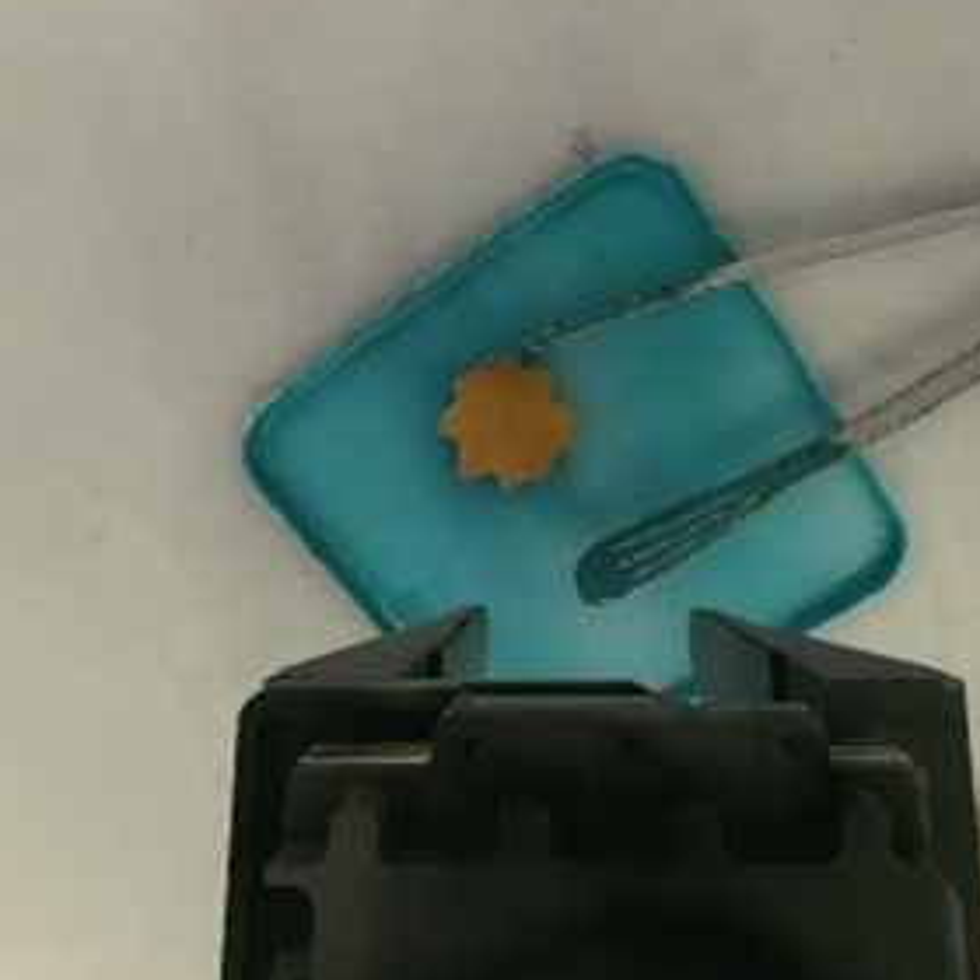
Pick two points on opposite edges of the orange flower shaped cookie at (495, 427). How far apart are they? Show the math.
Physical size: about 3.5 cm
Edge pixels: (459, 444), (552, 402)
Size in pixels = sqrt((552 - 459)^2 + (444 - 402)^2) = 102 px
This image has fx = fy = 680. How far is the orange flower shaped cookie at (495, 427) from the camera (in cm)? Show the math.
Depth = focal length * physical size / size in pixels = 680 * 3.5 / 102 = 23.3 cm
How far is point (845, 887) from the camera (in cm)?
7.8
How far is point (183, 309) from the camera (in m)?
0.244
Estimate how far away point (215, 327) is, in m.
0.246
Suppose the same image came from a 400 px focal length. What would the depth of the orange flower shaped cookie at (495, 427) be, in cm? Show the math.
Depth = focal length * physical size / size in pixels = 400 * 3.5 / 102 = 13.7 cm
